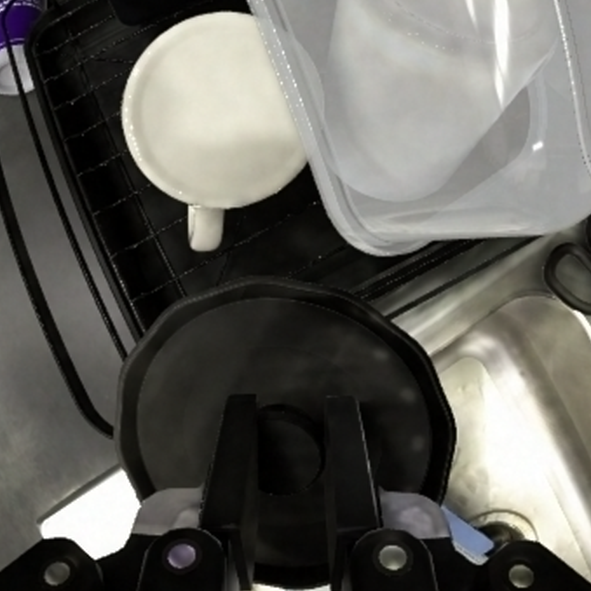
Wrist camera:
<question>Is point 7,372 nearer to the point the photo was taken from than the black dish rack at 0,180? Reply YES or NO.</question>
<answer>NO</answer>
<question>is the camera less than 20 centimetres away from the translucent plastic container at 475,28
Reply YES or NO.</question>
<answer>YES</answer>
<question>Does point 485,326 appear deeper in the image than point 208,196? Reply YES or NO.</question>
<answer>YES</answer>
<question>Please report the distance between the lens and point 433,548. A rough figure will do. Spell it out.</question>
<answer>six centimetres</answer>
<question>What's the length of the vector from the translucent plastic container at 475,28 to the black dish rack at 0,180? A rough figure will do. Spell it out.</question>
<answer>eighteen centimetres</answer>
<question>how far point 51,95 from point 384,457
A rough figure will do. Spell it out.</question>
<answer>twenty-nine centimetres</answer>
<question>which is deeper point 51,95 or point 427,447</question>
<answer>point 51,95</answer>
